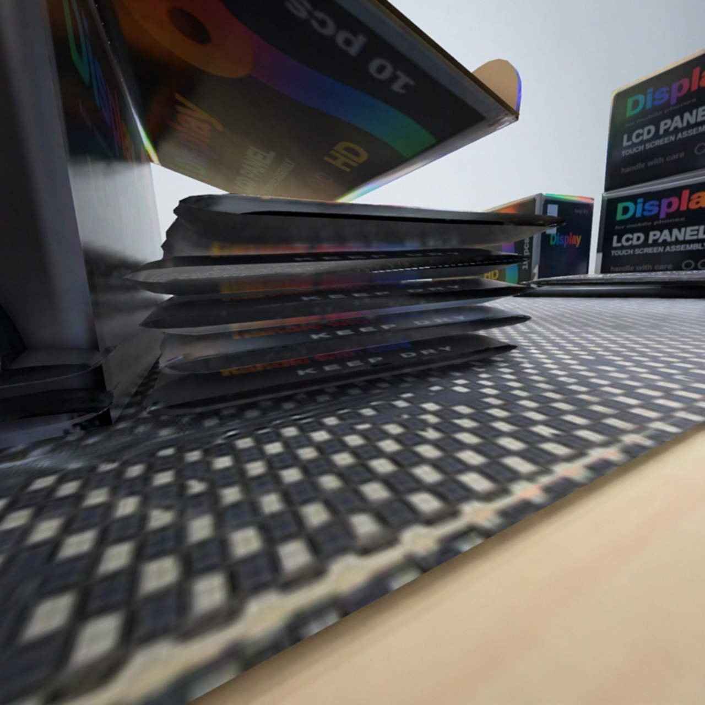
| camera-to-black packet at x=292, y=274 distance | 223 mm |
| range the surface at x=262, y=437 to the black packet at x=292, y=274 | 178 mm |
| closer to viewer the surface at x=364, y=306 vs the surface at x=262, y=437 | the surface at x=262, y=437 |
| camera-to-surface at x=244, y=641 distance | 26 mm |
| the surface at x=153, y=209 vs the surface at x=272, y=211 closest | the surface at x=272, y=211 |
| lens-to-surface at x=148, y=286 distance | 60 mm |
